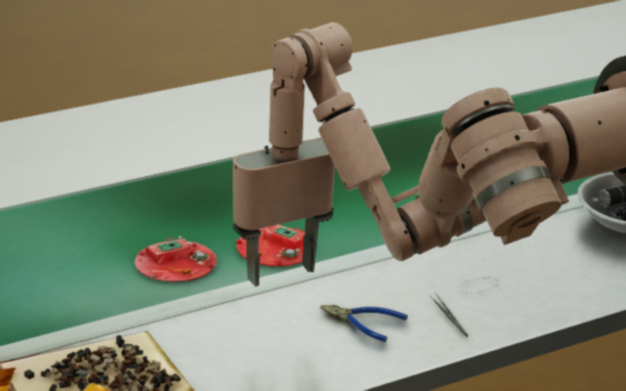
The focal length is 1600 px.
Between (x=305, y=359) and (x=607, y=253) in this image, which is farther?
(x=607, y=253)

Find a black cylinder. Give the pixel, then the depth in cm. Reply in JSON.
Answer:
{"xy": [612, 197], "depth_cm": 266.8}

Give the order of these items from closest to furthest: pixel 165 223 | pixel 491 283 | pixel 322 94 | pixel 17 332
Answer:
pixel 322 94
pixel 17 332
pixel 491 283
pixel 165 223

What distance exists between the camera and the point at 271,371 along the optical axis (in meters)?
2.222

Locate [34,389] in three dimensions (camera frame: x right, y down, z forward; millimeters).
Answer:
(-372, 260, 2135)

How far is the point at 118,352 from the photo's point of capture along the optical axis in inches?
87.41

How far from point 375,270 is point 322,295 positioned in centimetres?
11.5

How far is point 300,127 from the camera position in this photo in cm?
217.1

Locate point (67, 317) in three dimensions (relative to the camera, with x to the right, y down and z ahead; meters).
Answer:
(-0.360, 0.179, 2.345)

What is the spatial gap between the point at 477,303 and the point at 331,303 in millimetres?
221

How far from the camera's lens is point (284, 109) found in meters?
2.146

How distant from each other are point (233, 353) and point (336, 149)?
1.143ft

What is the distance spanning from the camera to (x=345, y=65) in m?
2.184

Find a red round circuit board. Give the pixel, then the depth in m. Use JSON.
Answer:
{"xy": [187, 256], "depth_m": 2.502}

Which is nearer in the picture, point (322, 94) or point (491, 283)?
point (322, 94)

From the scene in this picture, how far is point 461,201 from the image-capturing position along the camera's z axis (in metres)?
1.994

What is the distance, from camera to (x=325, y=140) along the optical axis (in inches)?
84.19

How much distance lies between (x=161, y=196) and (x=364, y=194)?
63.1 cm

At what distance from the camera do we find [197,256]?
8.175 ft

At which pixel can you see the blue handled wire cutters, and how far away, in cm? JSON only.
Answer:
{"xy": [335, 309], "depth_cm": 235.8}
